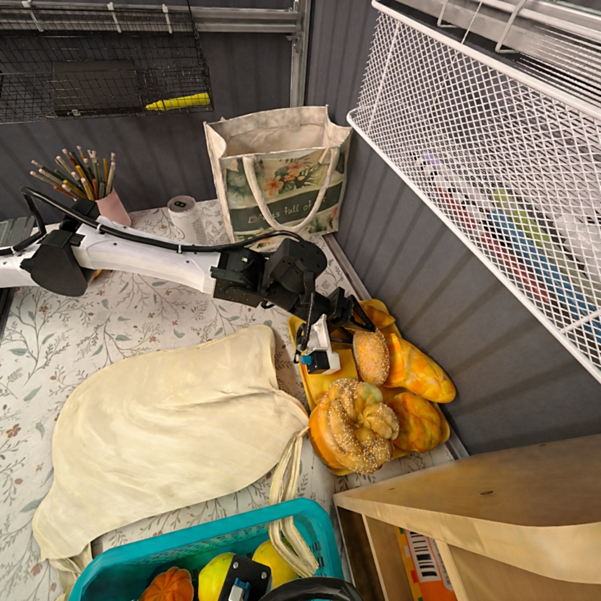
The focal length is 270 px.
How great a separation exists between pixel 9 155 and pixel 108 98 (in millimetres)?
334

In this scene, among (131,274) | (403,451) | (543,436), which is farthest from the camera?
(131,274)

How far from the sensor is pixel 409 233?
47.3cm

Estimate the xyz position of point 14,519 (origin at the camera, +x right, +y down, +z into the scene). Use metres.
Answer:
(-0.388, 0.298, 0.360)

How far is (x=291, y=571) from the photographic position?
31.1cm

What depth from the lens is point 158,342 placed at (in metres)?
0.520

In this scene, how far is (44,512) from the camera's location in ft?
1.171

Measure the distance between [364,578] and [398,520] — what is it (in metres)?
0.259

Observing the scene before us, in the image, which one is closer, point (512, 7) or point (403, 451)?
point (512, 7)

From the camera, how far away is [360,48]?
468 millimetres

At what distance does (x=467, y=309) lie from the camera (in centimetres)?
39.6

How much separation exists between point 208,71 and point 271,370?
0.528 meters

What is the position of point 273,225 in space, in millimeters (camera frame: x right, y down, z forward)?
(-56, -156, 553)

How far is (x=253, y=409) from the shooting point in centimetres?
42.1

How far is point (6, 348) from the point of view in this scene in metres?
0.493

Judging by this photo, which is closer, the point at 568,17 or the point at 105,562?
the point at 568,17

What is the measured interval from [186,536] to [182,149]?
0.799 m
